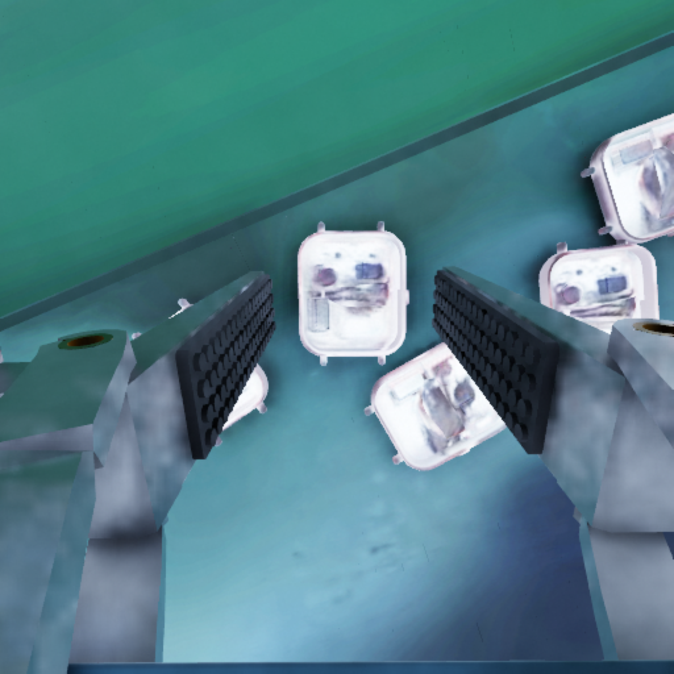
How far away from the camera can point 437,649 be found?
161mm

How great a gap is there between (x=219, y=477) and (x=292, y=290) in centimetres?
8.1

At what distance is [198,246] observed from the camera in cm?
15.0

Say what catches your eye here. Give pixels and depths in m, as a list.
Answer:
- pink casing [342, 278]: 0.146 m

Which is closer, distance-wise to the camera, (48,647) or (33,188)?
(48,647)

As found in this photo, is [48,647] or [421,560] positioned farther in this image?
[421,560]

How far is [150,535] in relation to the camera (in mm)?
54

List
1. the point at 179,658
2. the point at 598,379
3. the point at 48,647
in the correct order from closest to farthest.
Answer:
the point at 48,647 → the point at 598,379 → the point at 179,658

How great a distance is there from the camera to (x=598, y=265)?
5.69 inches

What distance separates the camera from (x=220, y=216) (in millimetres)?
150

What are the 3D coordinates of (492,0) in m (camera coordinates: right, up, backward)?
(0.057, 0.123, -0.143)

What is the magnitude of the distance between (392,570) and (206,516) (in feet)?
0.26

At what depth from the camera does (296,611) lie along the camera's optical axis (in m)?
0.16

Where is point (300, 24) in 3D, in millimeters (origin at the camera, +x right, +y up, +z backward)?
(-13, 116, -144)

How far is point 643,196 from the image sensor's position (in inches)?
5.66

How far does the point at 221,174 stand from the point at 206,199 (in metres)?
0.01

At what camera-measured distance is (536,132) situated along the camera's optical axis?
146mm

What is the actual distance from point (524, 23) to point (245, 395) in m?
0.17
